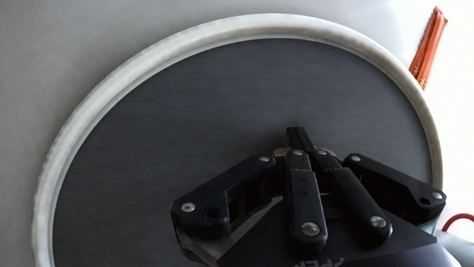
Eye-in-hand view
| gap fingertips the orange stick packet located at <426, 62> | 0.206 m. |
| depth of the surface at <395, 165> | 0.228 m. |
| shift to point the fingers at the surface at <395, 165> | 0.114 m to the right; 0.047 m down. |
| wrist image vertical delta from the tool axis to the surface at <243, 44> | 0.064 m up. |
| the surface at <243, 44> sideways distance from gripper | 0.033 m to the left. |
| TCP to the surface at <243, 44> along tool axis | 0.010 m. |
